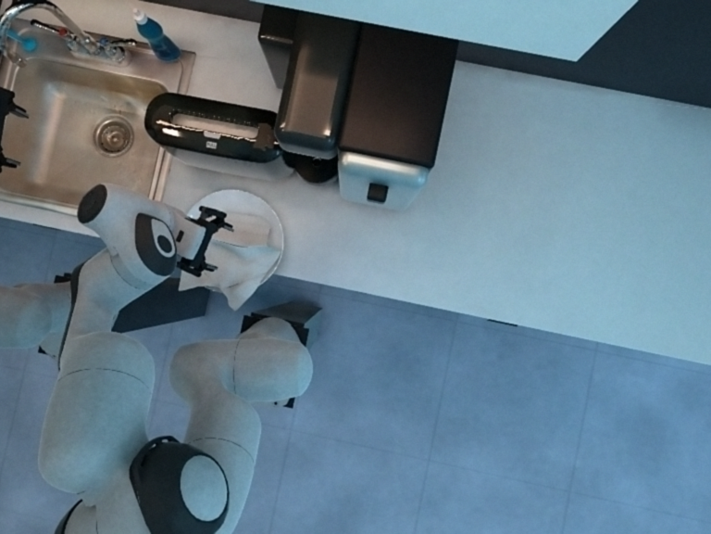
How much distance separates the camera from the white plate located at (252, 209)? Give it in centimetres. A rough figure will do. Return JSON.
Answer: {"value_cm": 113}
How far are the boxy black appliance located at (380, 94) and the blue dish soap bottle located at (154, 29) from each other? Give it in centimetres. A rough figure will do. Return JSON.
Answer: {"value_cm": 57}
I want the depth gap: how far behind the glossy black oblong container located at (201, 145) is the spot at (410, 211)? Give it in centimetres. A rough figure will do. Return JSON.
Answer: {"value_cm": 19}
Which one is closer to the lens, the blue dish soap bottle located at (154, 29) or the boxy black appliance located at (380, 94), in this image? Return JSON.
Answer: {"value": "boxy black appliance"}
